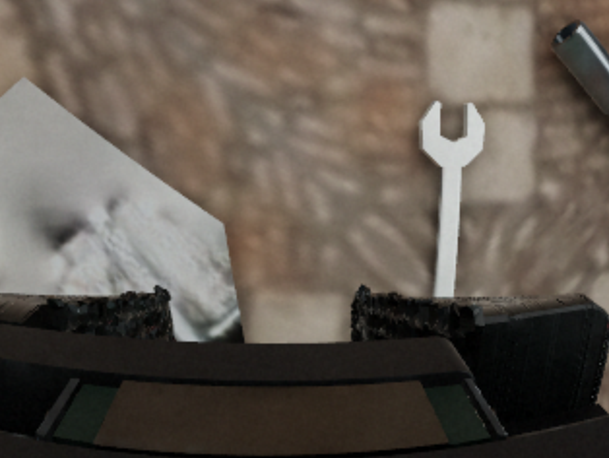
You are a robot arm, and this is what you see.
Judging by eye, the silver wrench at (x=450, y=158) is 24.1 cm from the camera.
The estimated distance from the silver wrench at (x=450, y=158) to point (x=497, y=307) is 18.5 cm.
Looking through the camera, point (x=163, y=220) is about 23.3 cm away.
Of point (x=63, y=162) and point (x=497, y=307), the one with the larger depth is point (x=63, y=162).
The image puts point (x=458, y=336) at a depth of 6.8 cm.
